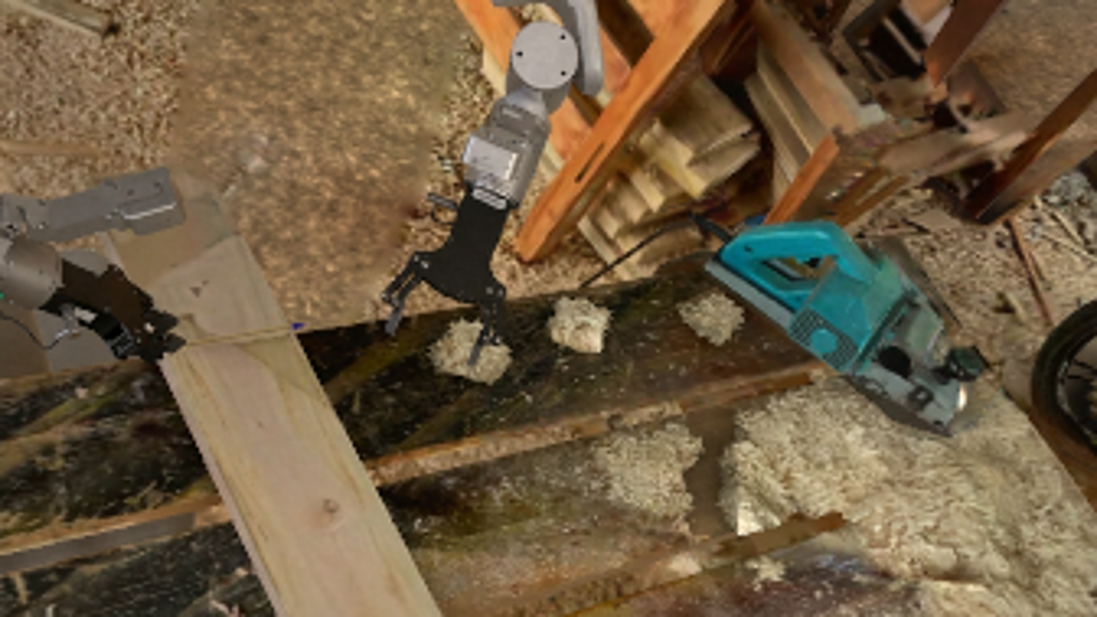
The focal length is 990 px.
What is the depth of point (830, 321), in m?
1.210
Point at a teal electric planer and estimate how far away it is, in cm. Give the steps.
Position in the image: (889, 357)
Edge pixels: (741, 224), (971, 391)
Size in pixels = sqrt((971 - 741)^2 + (391 - 224)^2) = 284 px
True size ≈ 36.7 cm
Depth = focal length * true size / size in pixels = 990 * 36.7 / 284 = 127.9 cm
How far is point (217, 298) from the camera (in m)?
1.032
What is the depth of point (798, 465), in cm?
118.8
